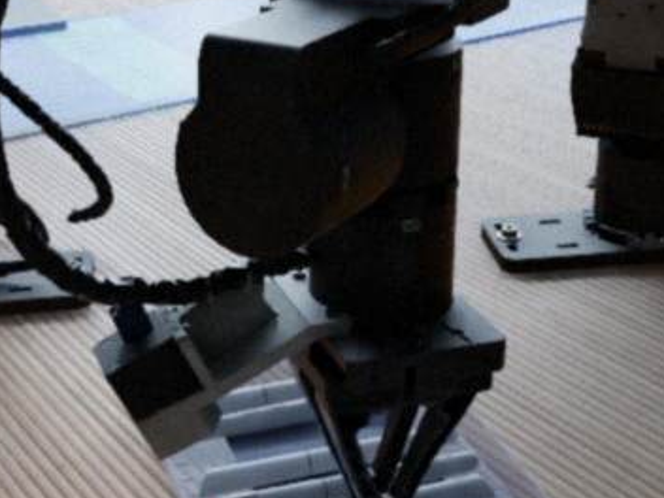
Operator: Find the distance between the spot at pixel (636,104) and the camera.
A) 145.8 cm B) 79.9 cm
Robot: B
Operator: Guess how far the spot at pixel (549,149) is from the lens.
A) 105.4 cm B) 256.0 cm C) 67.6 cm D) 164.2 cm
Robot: A
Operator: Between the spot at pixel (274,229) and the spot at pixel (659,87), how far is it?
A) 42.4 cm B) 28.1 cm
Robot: A
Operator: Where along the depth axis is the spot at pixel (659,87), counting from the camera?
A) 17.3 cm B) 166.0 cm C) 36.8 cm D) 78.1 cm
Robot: D
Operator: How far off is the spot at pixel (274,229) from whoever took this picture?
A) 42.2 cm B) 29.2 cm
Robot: A
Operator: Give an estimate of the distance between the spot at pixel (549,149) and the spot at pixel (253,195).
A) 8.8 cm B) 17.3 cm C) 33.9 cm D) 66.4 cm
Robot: D
